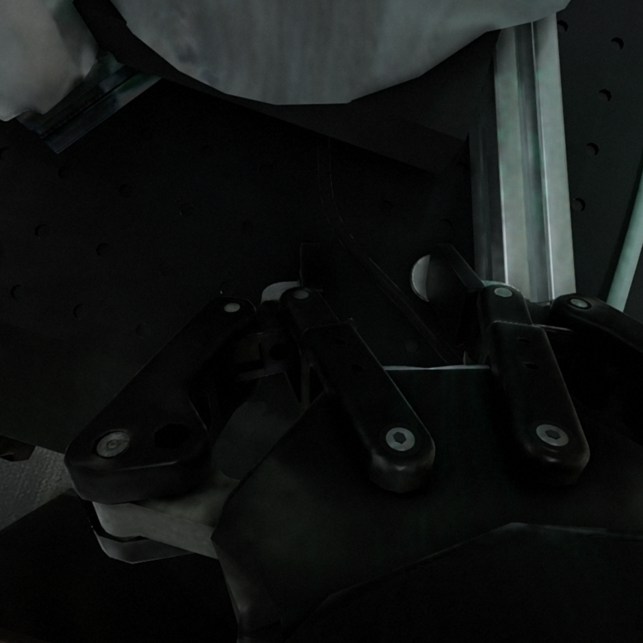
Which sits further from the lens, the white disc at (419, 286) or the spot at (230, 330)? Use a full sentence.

For the spot at (230, 330) versus the white disc at (419, 286), the deeper object is the white disc at (419, 286).

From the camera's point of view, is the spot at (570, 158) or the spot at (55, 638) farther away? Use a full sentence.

Comparing the spot at (570, 158) and the spot at (55, 638), the more distant object is the spot at (55, 638).

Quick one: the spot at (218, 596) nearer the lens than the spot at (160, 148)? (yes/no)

No.

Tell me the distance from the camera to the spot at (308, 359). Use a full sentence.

The camera is separated from the spot at (308, 359) by 9.7cm.

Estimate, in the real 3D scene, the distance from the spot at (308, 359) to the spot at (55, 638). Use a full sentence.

Going straight from the spot at (308, 359) to the spot at (55, 638) covers 70.3cm.

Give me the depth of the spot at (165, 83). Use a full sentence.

The estimated depth of the spot at (165, 83) from the camera is 17.8cm.

